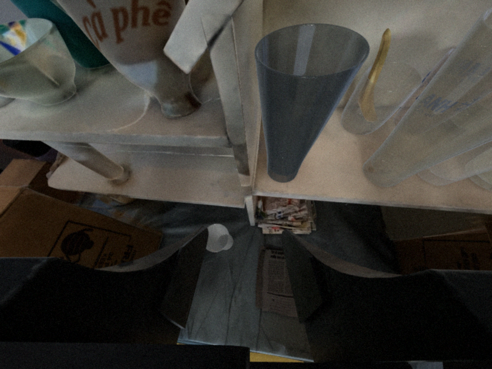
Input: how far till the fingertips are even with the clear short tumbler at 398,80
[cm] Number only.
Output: 21.2
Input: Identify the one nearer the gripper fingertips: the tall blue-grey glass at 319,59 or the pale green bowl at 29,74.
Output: tall blue-grey glass
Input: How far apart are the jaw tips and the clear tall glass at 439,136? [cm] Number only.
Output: 20.3
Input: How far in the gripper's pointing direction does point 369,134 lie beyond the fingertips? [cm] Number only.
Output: 20.0
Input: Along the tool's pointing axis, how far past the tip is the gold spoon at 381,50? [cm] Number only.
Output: 17.3
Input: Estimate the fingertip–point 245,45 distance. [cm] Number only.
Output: 14.0
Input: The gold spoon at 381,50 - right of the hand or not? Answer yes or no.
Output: Yes.
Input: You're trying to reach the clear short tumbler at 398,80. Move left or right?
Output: right
